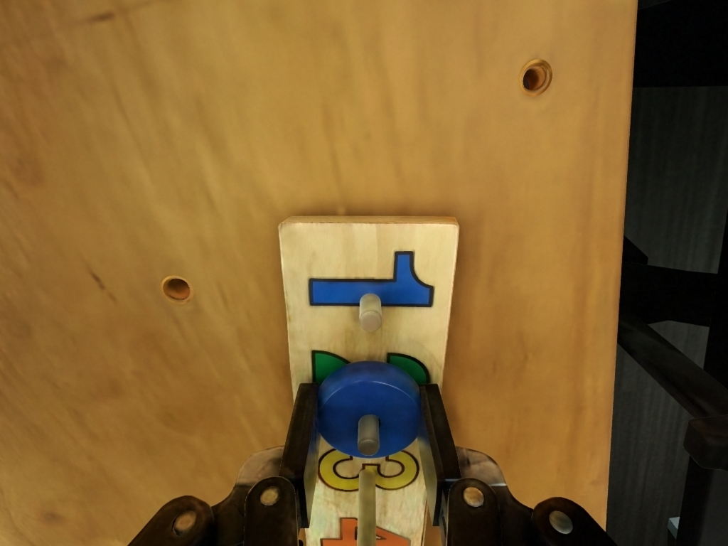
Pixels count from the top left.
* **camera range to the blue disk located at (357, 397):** 13 cm
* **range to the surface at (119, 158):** 12 cm
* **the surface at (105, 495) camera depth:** 18 cm
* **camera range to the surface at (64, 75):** 11 cm
